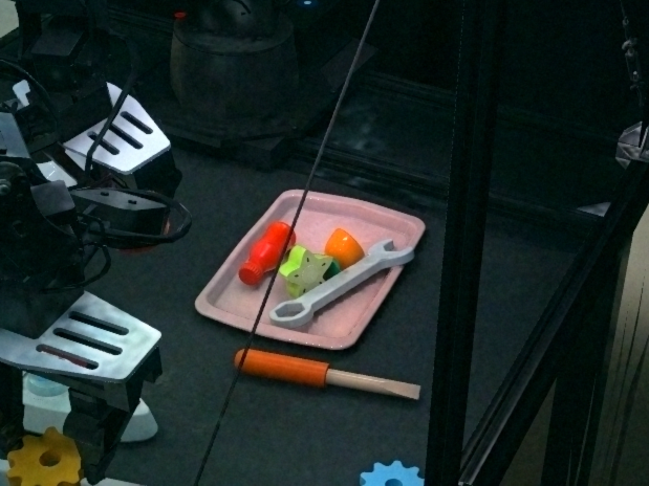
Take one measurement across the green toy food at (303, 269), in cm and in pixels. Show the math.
True size ~ 4.5 cm
Edge pixels: (293, 297), (310, 251)
Apparent size = sqrt((310 - 293)**2 + (297 - 251)**2) = 49 px
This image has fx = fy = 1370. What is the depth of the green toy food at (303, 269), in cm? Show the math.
Distance = focal length * true size / apparent size = 1370 * 4.5 / 49 = 125.8 cm
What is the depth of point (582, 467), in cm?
163.3
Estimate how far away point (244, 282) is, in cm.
122.5
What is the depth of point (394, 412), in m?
1.109
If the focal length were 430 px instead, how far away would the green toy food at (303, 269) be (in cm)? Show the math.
Distance = focal length * true size / apparent size = 430 * 4.5 / 49 = 39.5 cm
